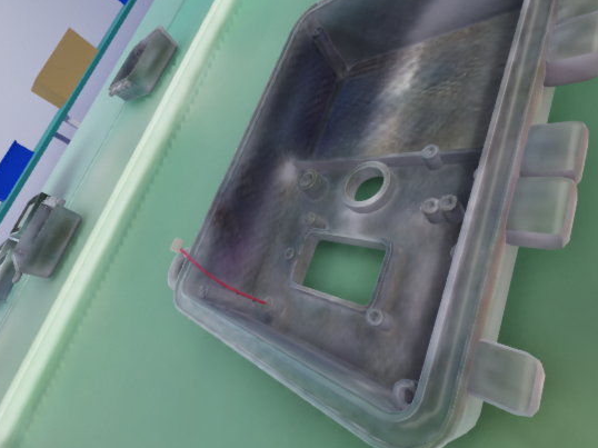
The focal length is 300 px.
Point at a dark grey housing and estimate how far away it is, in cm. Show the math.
Location: (454, 213)
Edge pixels: (231, 159), (572, 225)
Apparent span = √((572 − 231)² + (225 − 159)²) = 347 px
Real span ≈ 9.7 cm
Distance = focal length × real span ÷ apparent span = 300 × 9.7 ÷ 347 = 8.4 cm
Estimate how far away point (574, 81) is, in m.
0.06
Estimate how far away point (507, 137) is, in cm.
5.8
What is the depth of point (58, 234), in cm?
37.1
